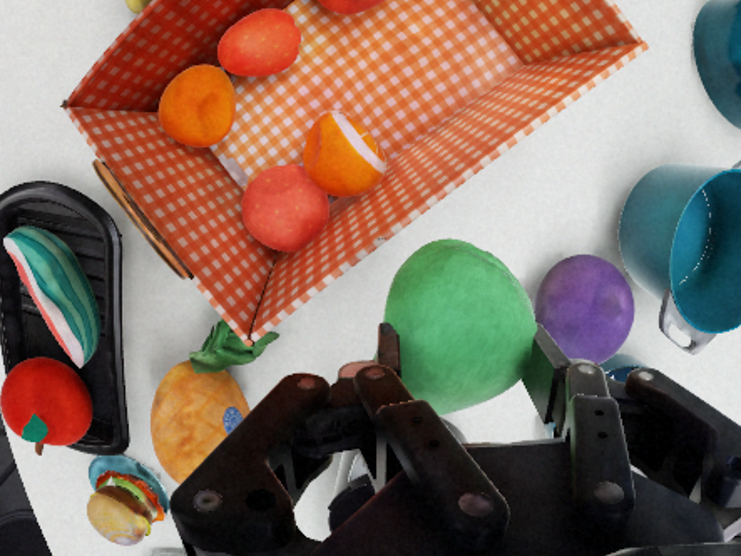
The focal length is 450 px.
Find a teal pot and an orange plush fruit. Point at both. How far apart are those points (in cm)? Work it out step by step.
Teal pot: at (695, 250), depth ≈ 30.7 cm
Orange plush fruit: at (333, 163), depth ≈ 24.1 cm
Difference in the image plane ≈ 29.4 cm
Depth difference = 30.7 - 24.1 = 6.6 cm
Straight-line distance = √(difference in the image plane² + depth difference²) = √(29.4² + 6.6²) = 30.1 cm
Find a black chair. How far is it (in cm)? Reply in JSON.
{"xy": [29, 550], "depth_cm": 93.2}
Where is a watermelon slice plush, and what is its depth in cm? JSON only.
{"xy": [45, 255], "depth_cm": 28.5}
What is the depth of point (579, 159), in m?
0.292
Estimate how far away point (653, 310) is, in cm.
32.5
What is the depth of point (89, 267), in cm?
32.6
